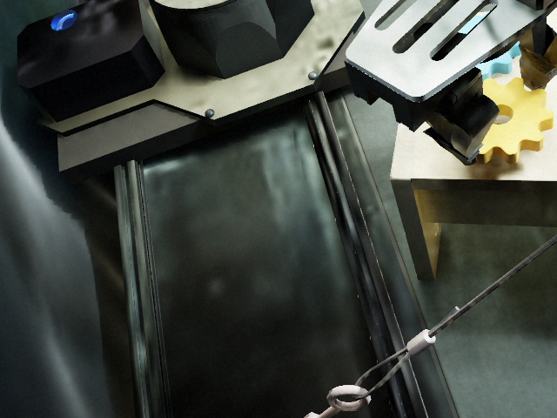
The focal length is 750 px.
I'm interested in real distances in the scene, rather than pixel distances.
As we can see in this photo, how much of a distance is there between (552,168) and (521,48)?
6.6cm

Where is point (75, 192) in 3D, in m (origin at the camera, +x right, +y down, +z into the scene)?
(-0.201, -0.017, 0.745)

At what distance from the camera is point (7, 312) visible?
1.324 feet

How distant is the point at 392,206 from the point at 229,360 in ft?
0.545

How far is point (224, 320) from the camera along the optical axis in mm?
554

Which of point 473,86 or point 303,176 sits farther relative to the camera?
point 303,176

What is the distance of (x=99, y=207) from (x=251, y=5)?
301mm

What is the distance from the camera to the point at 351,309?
530mm

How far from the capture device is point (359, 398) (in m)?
0.273

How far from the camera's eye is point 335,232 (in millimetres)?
567

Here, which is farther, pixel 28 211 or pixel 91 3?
pixel 91 3

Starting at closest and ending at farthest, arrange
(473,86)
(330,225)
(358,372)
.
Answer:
(473,86)
(358,372)
(330,225)

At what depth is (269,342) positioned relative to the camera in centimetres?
53.4

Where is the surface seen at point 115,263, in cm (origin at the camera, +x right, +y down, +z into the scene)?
(-16.2, 5.4, 74.6)

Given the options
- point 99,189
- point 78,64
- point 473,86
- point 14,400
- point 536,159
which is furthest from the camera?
point 99,189

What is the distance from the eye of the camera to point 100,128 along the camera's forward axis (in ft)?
2.115

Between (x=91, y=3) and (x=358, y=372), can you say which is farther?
(x=91, y=3)

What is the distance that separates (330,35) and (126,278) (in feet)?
0.843

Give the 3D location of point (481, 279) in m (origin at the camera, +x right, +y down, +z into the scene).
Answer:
(0.139, 0.048, 0.513)

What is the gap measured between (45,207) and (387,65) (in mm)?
402

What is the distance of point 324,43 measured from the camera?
617 mm

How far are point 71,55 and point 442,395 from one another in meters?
0.400

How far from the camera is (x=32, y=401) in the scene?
15.58 inches
